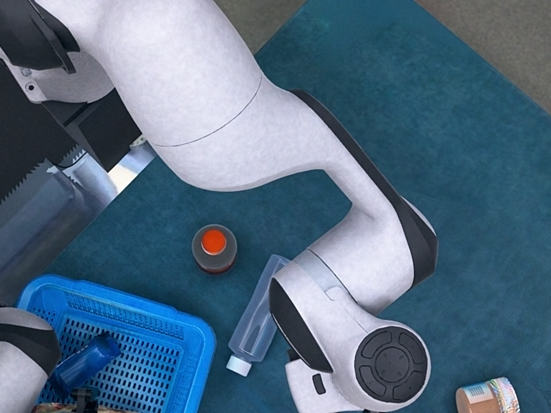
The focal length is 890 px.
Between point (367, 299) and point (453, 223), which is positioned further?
point (453, 223)

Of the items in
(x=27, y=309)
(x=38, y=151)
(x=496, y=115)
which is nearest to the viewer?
(x=27, y=309)

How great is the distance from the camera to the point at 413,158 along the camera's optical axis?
1.350m

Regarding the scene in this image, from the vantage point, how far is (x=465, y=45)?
1387mm

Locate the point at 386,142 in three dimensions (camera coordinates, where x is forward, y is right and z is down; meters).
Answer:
(1.352, 0.170, -0.098)

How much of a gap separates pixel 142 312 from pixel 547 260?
0.610 m

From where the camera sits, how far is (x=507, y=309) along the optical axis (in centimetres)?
131.5

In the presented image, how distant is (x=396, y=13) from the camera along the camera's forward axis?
4.561 feet

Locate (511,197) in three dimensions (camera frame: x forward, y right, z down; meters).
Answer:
(1.346, 0.361, -0.014)

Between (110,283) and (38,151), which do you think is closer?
(110,283)

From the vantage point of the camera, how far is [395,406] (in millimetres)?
807

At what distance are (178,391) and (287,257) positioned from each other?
0.249m

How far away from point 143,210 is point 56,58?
2.088ft

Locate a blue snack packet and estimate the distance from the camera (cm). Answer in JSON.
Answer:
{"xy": [72, 377], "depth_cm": 122.9}

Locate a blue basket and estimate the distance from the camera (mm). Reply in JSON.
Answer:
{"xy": [196, 333], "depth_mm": 1201}

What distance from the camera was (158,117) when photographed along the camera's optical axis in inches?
26.71

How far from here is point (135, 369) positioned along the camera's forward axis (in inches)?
50.13

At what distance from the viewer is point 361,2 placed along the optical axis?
1391 millimetres

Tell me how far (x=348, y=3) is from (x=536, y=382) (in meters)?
0.645
